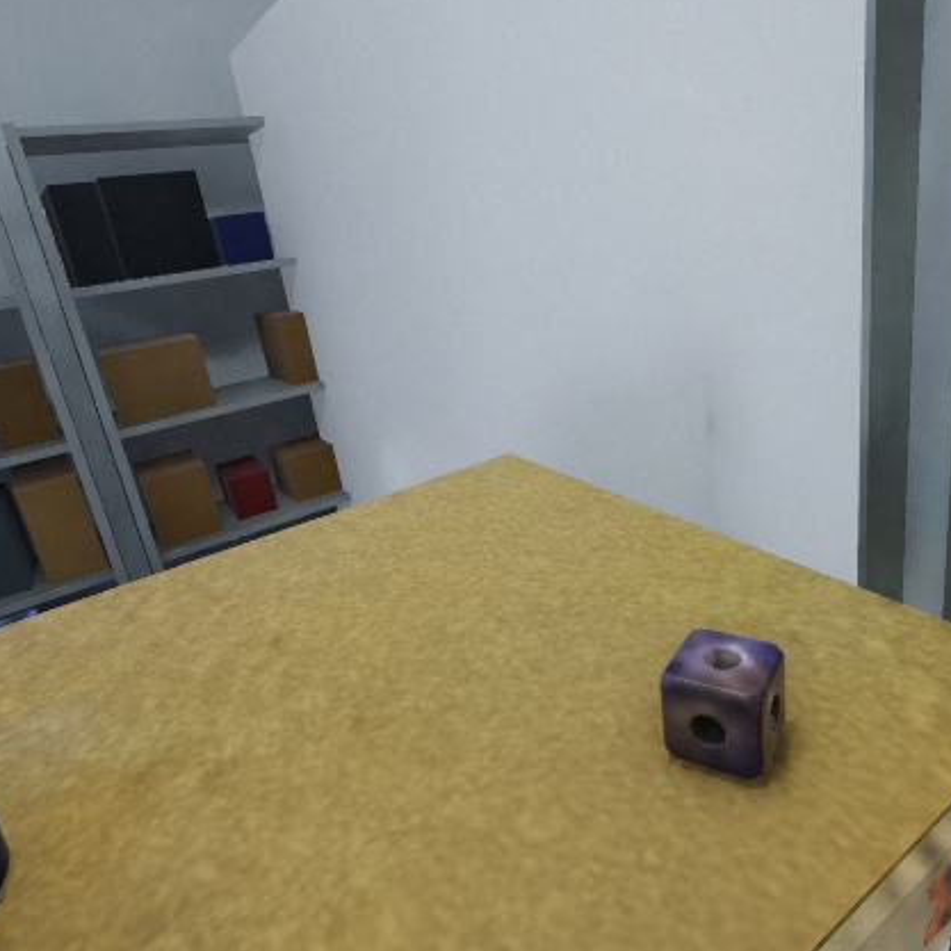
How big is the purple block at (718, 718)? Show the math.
Real size ≈ 4.6 cm
Endpoints: (707, 768), (737, 634)
Size in the image = √((737 − 707)² + (768 − 634)²) = 137 px
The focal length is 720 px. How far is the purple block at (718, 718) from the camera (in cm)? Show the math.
Depth = focal length × real size ÷ size in the image = 720 × 4.6 ÷ 137 = 24.2 cm
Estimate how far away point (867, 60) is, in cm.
29.5
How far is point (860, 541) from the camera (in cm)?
36.5
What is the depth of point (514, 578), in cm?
38.6
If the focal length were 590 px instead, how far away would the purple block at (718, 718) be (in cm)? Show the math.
Depth = focal length × real size ÷ size in the image = 590 × 4.6 ÷ 137 = 19.8 cm
